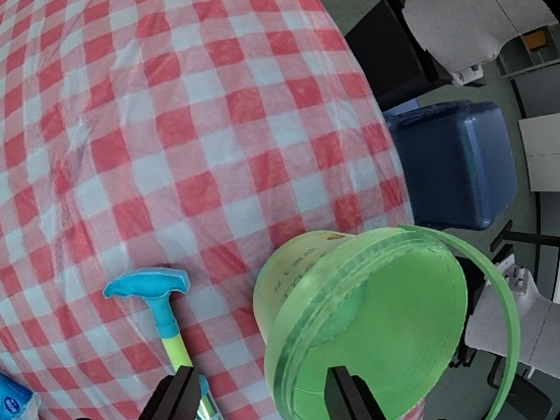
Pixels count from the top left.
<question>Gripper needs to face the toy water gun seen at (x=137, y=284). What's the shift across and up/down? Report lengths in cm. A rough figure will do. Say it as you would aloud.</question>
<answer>left ten centimetres and up two centimetres</answer>
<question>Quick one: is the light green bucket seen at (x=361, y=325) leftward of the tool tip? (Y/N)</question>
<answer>N</answer>
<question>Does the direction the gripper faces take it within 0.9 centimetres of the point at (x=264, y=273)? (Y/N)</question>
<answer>N</answer>
